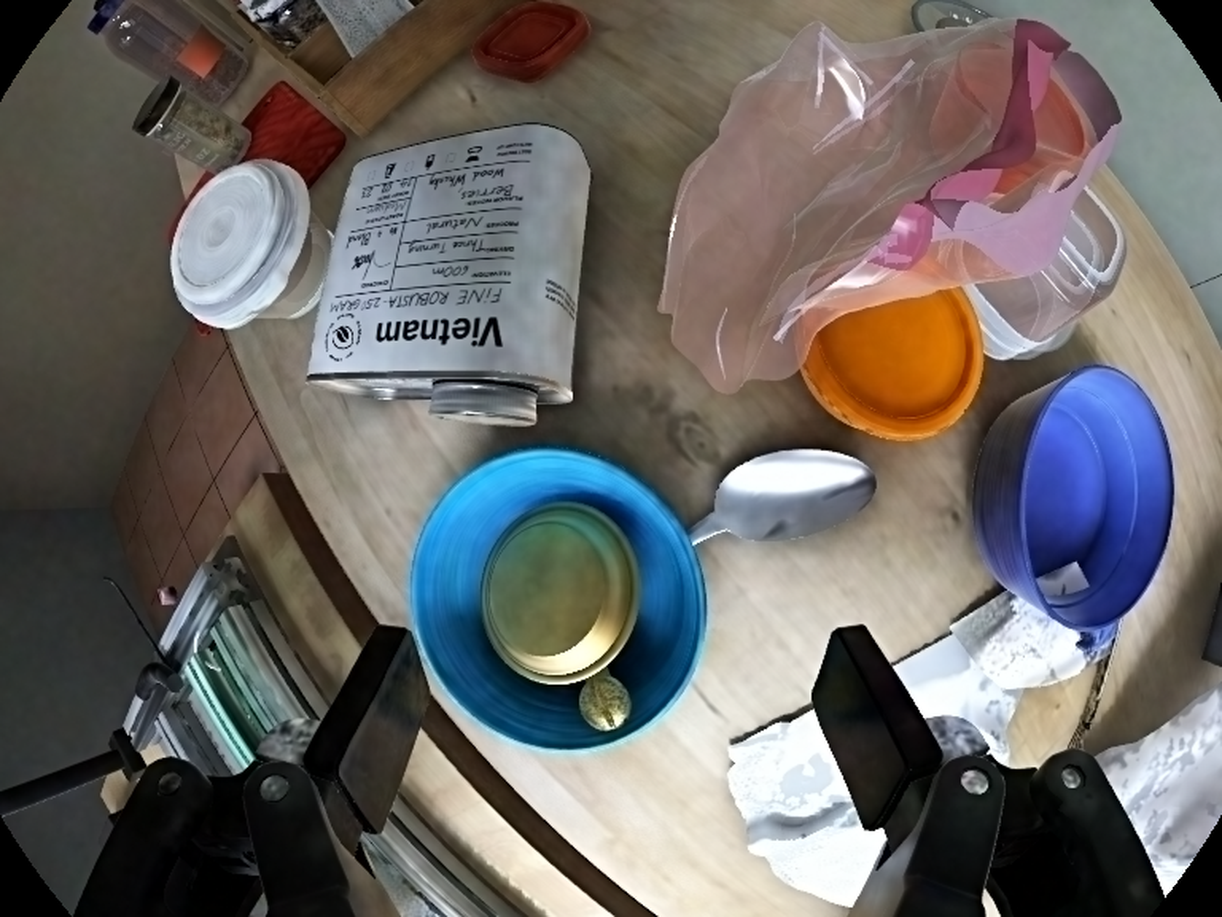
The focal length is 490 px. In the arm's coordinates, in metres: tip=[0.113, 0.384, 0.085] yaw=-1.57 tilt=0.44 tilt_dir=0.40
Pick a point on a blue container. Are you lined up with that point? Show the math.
Blue container: at (1076, 432)
Where the gripper would land: (658, 559)
Offset right in the picture ≈ 0.214 m
Offset up in the picture ≈ 0.052 m
Picture right, in the arm's axes = (cos(yaw), sin(yaw)) = (cos(-1.57), sin(-1.57)) = (0.001, -1.000)
Picture up, in the arm's axes = (-sin(yaw), cos(yaw)) = (1.000, 0.001)
Move = offset right × picture right + offset up × picture up = 0.214 × (0.001, -1.000) + 0.052 × (1.000, 0.001) = (0.052, -0.214) m
New position = tip + move = (0.113, 0.384) + (0.052, -0.214) = (0.165, 0.170) m
Distance to move = √(0.052² + (-0.214)²) = 0.220 m
Lined up (within 0.02 m)? 0.220 ≥ 0.02, so no
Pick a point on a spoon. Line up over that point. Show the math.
Spoon: at (790, 495)
Where the gripper would land: (658, 559)
Offset right in the picture ≈ 0.054 m
Offset up in the picture ≈ 0.025 m
Picture right, in the arm's axes = (cos(yaw), sin(yaw)) = (cos(-1.57), sin(-1.57)) = (0.001, -1.000)
Picture up, in the arm's axes = (-sin(yaw), cos(yaw)) = (1.000, 0.001)
Move = offset right × picture right + offset up × picture up = 0.054 × (0.001, -1.000) + 0.025 × (1.000, 0.001) = (0.025, -0.054) m
New position = tip + move = (0.113, 0.384) + (0.025, -0.054) = (0.138, 0.330) m
Distance to move = √(0.025² + (-0.054)²) = 0.060 m
Lined up already (within 0.02 m)? 0.060 ≥ 0.02, so no
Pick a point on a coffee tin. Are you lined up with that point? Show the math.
Coffee tin: at (460, 239)
Where the gripper would land: (658, 559)
Offset right in the picture ≈ -0.066 m
Offset up in the picture ≈ 0.120 m
Picture right, in the arm's axes = (cos(yaw), sin(yaw)) = (cos(-1.57), sin(-1.57)) = (0.001, -1.000)
Picture up, in the arm's axes = (-sin(yaw), cos(yaw)) = (1.000, 0.001)
Move = offset right × picture right + offset up × picture up = -0.066 × (0.001, -1.000) + 0.120 × (1.000, 0.001) = (0.120, 0.066) m
New position = tip + move = (0.113, 0.384) + (0.120, 0.066) = (0.233, 0.450) m
Distance to move = √(0.120² + 0.066²) = 0.137 m
Lined up (within 0.02 m)? 0.137 ≥ 0.02, so no
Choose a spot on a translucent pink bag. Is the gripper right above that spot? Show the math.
Translucent pink bag: at (869, 156)
Where the gripper would land: (658, 559)
Offset right in the picture ≈ 0.095 m
Offset up in the picture ≈ 0.164 m
Picture right, in the arm's axes = (cos(yaw), sin(yaw)) = (cos(-1.57), sin(-1.57)) = (0.001, -1.000)
Picture up, in the arm's axes = (-sin(yaw), cos(yaw)) = (1.000, 0.001)
Move = offset right × picture right + offset up × picture up = 0.095 × (0.001, -1.000) + 0.164 × (1.000, 0.001) = (0.164, -0.095) m
New position = tip + move = (0.113, 0.384) + (0.164, -0.095) = (0.277, 0.289) m
Distance to move = √(0.164² + (-0.095)²) = 0.190 m
Lined up (within 0.02 m)? 0.190 ≥ 0.02, so no
